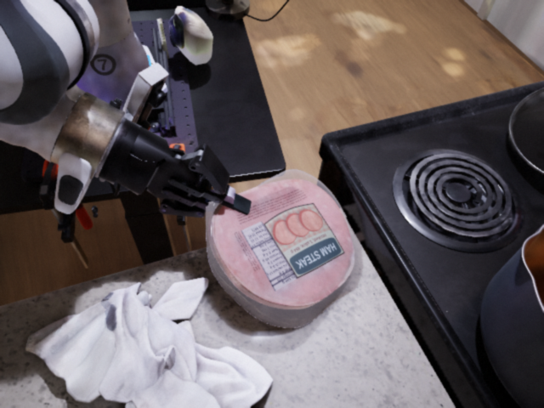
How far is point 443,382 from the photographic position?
54.2cm

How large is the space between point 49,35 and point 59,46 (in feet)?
0.05

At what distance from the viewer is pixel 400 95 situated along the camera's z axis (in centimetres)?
219.5

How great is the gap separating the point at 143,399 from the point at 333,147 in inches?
16.57

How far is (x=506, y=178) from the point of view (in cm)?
67.6

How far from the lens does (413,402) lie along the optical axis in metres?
0.52

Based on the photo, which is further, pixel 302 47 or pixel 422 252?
pixel 302 47

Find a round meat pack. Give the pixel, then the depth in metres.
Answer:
[262,262], 0.546 metres

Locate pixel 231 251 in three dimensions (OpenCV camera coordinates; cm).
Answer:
(-4.7, 5.5, 53.4)

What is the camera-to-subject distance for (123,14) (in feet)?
2.33

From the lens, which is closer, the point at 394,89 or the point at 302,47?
the point at 394,89

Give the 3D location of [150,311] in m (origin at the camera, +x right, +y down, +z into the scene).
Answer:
(-0.138, 0.122, 0.516)

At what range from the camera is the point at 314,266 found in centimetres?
58.1

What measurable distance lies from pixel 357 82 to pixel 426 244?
69.69 inches

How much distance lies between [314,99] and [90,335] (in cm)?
180.9

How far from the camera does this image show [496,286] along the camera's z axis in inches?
19.39

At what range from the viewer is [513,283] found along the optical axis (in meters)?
0.45

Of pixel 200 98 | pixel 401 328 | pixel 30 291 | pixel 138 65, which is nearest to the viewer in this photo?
pixel 401 328
